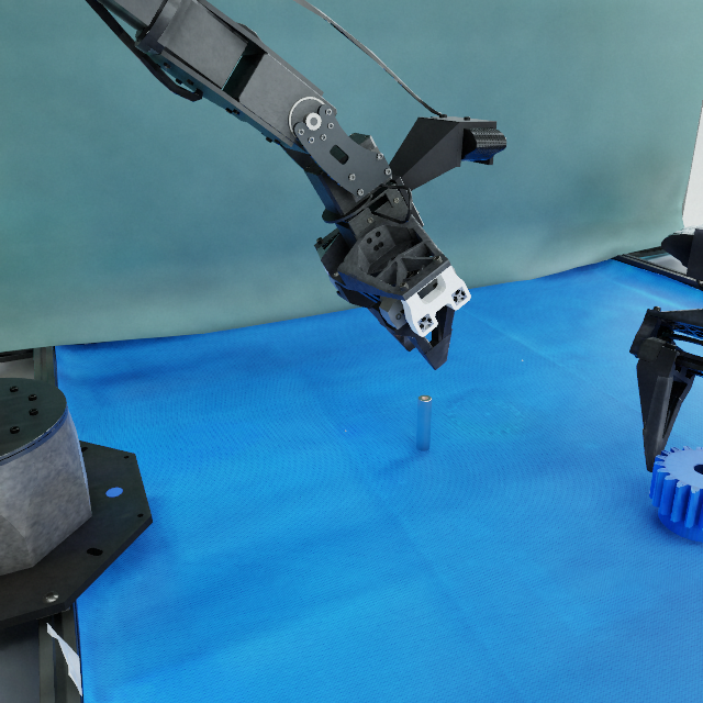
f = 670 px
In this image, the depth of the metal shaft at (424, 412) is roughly 57.4 centimeters.
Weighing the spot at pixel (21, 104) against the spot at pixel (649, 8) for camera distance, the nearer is the spot at pixel (21, 104).
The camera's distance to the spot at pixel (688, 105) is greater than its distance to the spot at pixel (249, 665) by 69.4 centimeters.
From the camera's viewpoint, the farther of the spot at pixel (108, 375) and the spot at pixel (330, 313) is the spot at pixel (330, 313).
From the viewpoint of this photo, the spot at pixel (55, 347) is 77.8 centimeters away.
